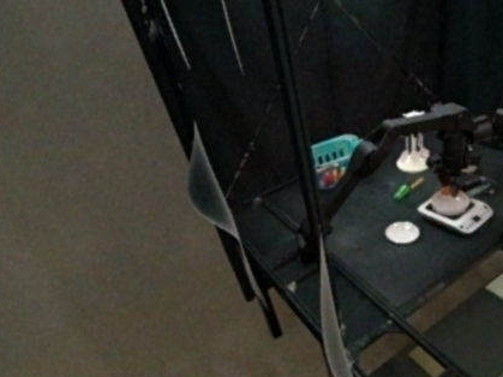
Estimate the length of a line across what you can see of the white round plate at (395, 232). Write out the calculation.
Real span ≈ 10.0 cm
Edge pixels: (385, 232), (418, 232)
Span in pixels = 418 − 385 = 33 px
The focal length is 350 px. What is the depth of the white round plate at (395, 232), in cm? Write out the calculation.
Distance = focal length × real span / span in pixels = 350 × 10.0 / 33 = 106.1 cm
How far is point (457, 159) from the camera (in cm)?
98.5
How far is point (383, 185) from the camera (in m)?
1.33
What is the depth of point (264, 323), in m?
1.88
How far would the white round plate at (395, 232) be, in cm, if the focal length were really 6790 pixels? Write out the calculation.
Distance = focal length × real span / span in pixels = 6790 × 10.0 / 33 = 2057.6 cm
